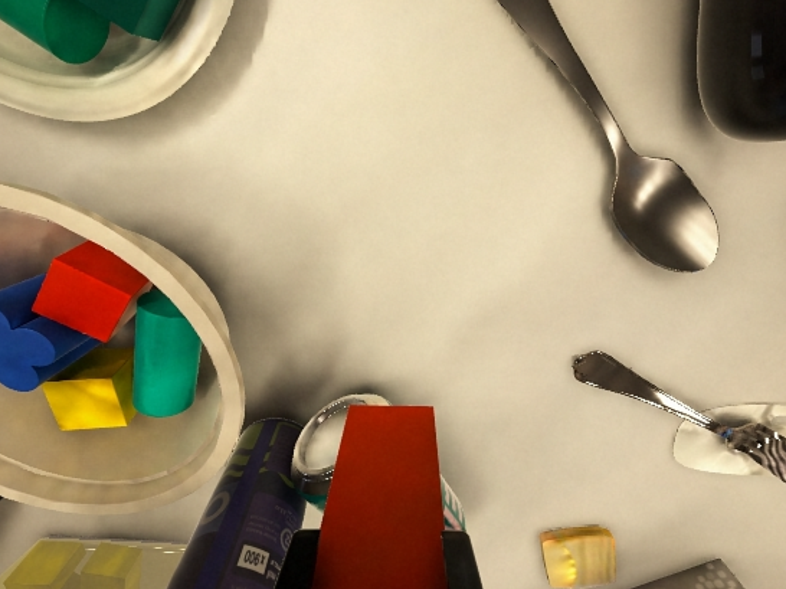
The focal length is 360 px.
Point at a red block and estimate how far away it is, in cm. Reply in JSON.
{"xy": [377, 464], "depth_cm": 10.0}
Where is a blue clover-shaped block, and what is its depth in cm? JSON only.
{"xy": [45, 342], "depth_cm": 14.7}
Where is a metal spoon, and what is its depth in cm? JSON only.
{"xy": [644, 190], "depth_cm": 17.3}
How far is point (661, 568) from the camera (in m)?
0.309
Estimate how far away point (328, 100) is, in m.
0.156
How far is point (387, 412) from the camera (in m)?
0.119
